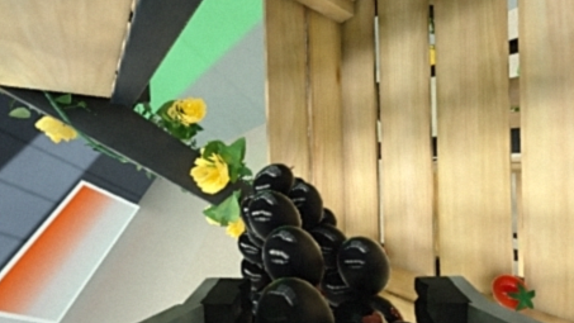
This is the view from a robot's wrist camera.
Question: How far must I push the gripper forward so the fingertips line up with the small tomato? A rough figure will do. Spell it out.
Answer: Five inches

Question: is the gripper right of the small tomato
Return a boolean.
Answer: False

